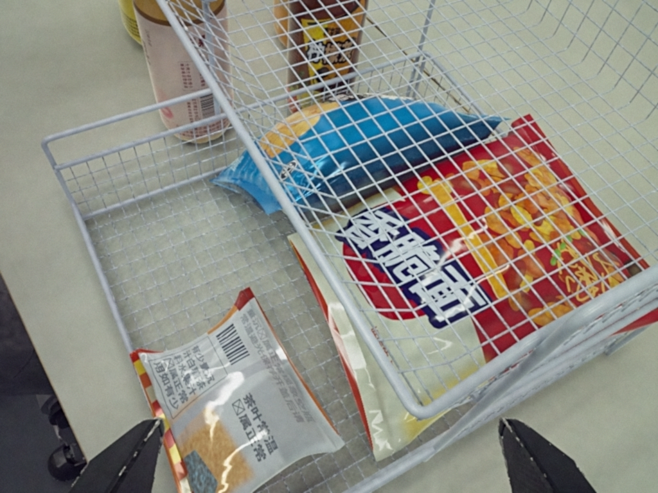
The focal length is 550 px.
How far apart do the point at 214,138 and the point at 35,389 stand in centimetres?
36.8

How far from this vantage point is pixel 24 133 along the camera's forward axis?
45.7 cm

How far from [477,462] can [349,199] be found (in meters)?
0.183

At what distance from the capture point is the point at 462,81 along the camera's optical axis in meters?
0.538

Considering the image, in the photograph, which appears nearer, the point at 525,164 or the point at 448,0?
the point at 525,164

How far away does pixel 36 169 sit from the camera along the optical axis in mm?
439

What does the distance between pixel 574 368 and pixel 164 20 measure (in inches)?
14.05

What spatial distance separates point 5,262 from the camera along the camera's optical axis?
393 millimetres

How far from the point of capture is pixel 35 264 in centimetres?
39.5

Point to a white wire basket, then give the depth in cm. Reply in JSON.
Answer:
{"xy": [498, 392], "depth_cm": 18.8}

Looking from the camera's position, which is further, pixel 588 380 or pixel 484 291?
pixel 588 380

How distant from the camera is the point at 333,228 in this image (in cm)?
35.1

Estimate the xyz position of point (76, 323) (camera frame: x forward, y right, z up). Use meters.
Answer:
(0.374, -0.170, -0.052)

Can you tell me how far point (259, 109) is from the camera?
1.623ft

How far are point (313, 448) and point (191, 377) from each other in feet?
0.250

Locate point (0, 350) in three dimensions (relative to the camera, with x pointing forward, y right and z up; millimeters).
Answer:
(519, -307, -98)

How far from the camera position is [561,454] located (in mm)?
116
